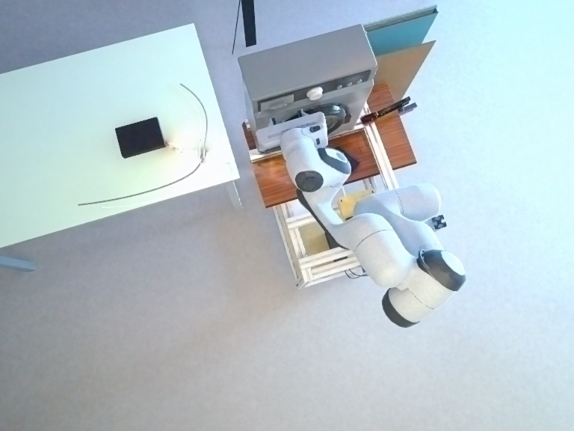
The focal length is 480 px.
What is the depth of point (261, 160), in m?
1.844
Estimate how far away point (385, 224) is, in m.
1.134
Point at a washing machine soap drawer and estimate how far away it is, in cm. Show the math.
Position in the image: (273, 105)
Opposite edges: (260, 107), (293, 98)
Span in pixels = √((293 − 260)² + (107 − 98)²) = 34 px
Actual span ≈ 10.1 cm
Depth = focal length × actual span ÷ span in pixels = 480 × 10.1 ÷ 34 = 142.6 cm
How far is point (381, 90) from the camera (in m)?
1.910
